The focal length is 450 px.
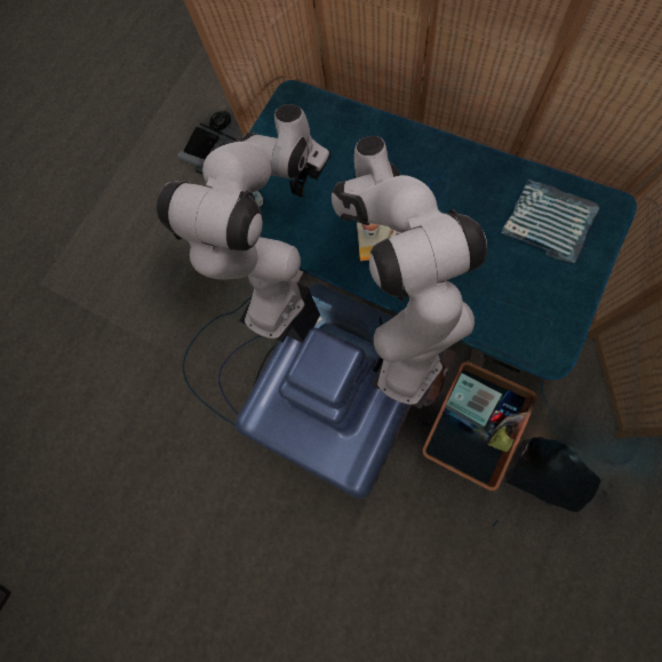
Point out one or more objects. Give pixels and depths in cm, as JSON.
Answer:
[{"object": "mint-green box", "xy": [478, 399], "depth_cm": 179.1}, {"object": "black bag", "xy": [533, 461], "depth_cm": 180.7}, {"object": "orange-brown crate", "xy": [468, 451], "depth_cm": 184.2}]

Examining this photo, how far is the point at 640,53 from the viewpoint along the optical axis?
135.5 cm

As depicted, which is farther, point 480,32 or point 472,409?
point 472,409

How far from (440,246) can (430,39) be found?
1.188 metres

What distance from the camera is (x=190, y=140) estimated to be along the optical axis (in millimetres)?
2634

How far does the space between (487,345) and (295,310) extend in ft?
2.094

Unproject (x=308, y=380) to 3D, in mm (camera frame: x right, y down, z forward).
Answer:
(-74, 157, 1461)

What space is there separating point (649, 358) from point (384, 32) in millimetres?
1568

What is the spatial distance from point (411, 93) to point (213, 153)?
50.72 inches

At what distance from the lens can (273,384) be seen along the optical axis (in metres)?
1.859

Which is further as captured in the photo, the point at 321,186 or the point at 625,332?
the point at 625,332

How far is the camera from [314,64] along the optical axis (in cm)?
201.0

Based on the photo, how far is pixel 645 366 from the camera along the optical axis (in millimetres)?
1743

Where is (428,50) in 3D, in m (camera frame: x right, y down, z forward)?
(0.353, -1.019, 1.630)

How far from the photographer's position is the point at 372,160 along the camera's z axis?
1.117 metres

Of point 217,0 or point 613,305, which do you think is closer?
point 217,0

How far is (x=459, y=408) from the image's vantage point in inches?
70.49

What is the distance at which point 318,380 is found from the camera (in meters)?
1.458
